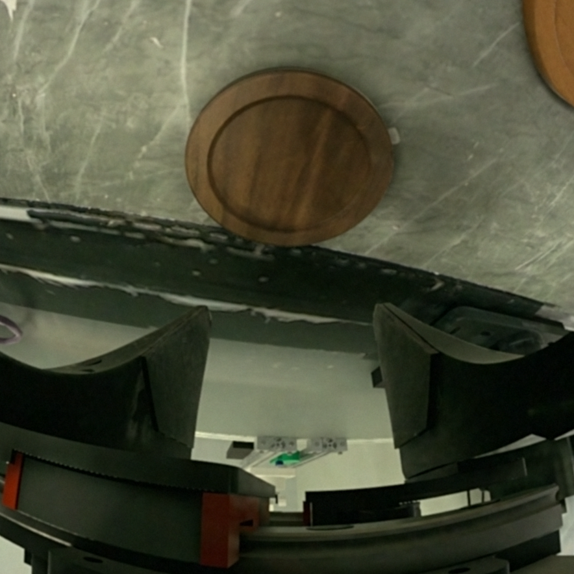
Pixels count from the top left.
**what's the real distance point (476, 72) to the dark brown wooden coaster at (259, 160)
In centimetres, please. Roughly is fine.**
10 cm

**what's the real distance point (556, 54) to point (36, 167)
In centimetres, please. Roughly is fine.**
24 cm

**what's the real distance point (126, 86) to point (36, 239)
In centimetres, please. Roughly is fine.**
12 cm

